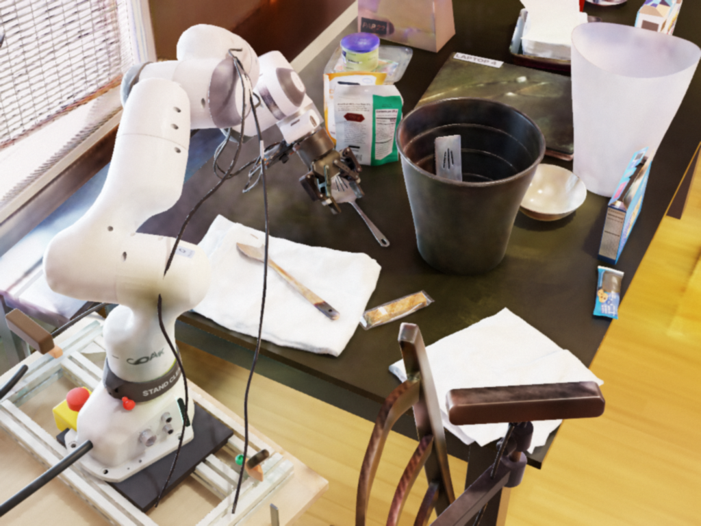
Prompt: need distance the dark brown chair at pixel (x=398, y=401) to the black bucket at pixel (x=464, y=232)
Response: Straight line: 0.51 metres.

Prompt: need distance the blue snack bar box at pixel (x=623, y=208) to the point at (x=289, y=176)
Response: Straight line: 0.72 metres.

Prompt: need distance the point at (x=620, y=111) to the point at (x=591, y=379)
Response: Straight line: 0.57 metres.

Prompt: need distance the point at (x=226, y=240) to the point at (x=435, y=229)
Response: Straight line: 0.42 metres.

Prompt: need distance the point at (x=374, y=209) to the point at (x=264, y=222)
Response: Straight line: 0.23 metres.

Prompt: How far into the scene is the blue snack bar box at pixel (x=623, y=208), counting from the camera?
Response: I'd say 2.05 metres.

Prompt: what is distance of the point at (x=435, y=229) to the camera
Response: Roughly 2.03 metres from the viewpoint.

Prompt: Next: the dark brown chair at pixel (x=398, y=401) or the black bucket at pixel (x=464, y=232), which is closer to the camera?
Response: That would be the dark brown chair.

